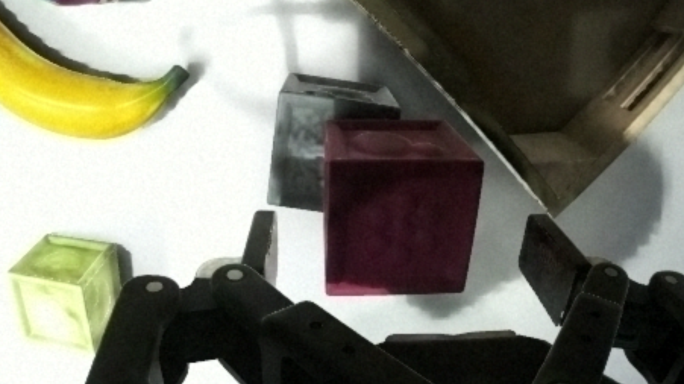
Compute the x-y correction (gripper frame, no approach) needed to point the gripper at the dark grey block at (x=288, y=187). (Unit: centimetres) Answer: 4.2 to the left and 1.1 down
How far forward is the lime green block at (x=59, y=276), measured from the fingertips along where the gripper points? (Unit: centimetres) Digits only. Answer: 6.2
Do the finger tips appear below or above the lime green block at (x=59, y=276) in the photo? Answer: above
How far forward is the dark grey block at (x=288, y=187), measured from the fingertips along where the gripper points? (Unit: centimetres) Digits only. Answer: 5.3
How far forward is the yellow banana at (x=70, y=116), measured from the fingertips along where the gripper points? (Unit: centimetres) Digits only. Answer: 7.2
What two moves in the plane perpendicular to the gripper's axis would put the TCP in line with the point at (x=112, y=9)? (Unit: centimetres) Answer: 14.4 to the left and 7.0 up
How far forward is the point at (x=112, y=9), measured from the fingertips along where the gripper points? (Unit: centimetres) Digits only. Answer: 10.8
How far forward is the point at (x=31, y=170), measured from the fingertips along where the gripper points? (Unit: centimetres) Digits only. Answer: 10.8
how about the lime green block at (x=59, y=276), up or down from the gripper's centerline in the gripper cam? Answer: down
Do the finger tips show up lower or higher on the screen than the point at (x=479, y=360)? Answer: higher
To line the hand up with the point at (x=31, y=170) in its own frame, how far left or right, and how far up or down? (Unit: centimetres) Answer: 21.4 to the left and 2.8 down
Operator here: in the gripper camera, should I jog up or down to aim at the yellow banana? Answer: up
